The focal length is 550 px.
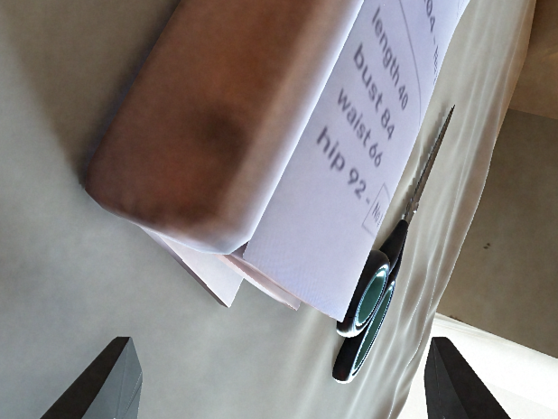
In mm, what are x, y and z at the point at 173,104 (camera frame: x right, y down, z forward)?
(-19, -19, 99)

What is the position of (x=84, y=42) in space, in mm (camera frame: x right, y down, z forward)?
(-33, -29, 96)

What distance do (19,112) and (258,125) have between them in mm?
39

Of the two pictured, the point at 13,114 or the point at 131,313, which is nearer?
the point at 13,114

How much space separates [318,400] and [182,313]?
0.194m

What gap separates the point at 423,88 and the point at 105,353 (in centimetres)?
13.6

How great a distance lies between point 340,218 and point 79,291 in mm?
74

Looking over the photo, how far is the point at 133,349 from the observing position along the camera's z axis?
0.371ft

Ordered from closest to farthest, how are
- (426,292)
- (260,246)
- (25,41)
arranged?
1. (25,41)
2. (260,246)
3. (426,292)

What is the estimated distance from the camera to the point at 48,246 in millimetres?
103

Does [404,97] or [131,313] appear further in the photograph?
[404,97]

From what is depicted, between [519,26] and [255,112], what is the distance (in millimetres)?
634

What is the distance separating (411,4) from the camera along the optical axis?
0.155 meters

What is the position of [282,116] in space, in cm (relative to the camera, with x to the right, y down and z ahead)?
(0.1, -1.7, 10.3)

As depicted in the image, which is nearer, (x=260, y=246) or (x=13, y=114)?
(x=13, y=114)

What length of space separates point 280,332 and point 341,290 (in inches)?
2.14

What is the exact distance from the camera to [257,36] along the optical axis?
4.00 inches

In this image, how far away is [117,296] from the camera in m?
0.125

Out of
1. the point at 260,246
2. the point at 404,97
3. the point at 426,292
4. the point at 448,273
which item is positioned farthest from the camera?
the point at 448,273

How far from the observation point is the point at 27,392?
0.110 m

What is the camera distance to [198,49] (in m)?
0.102

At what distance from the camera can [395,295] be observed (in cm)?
43.7

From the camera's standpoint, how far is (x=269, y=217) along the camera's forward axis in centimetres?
12.6
